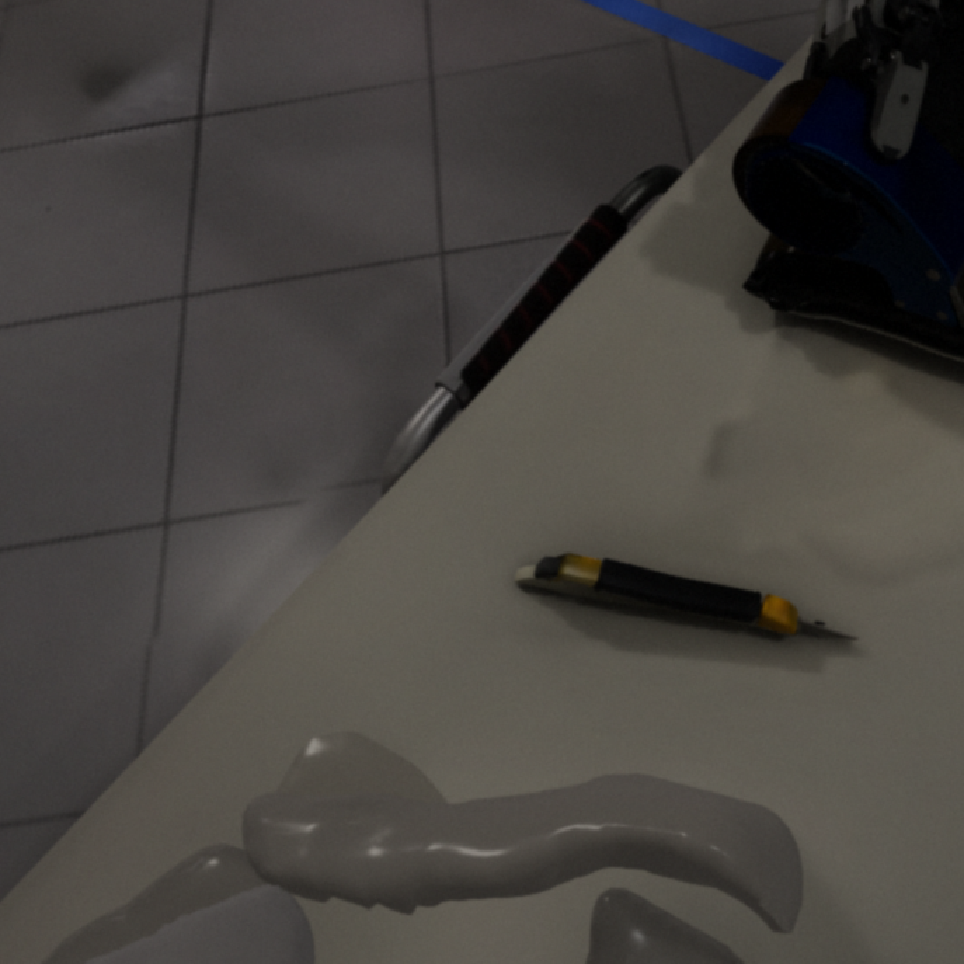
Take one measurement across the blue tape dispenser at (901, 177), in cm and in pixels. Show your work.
Physical span ≈ 8.0 cm
Edges: (854, 261), (927, 132)
Span in the image = √((927 − 854)² + (261 − 132)²) = 148 px
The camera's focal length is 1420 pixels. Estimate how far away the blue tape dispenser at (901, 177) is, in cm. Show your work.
Distance from the camera = focal length × physical span / span in the image = 1420 × 8.0 / 148 = 76.8 cm
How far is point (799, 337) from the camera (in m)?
0.847
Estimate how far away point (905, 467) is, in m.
0.783
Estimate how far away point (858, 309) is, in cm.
81.5
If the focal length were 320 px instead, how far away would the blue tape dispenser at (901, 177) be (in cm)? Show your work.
Distance from the camera = focal length × physical span / span in the image = 320 × 8.0 / 148 = 17.3 cm
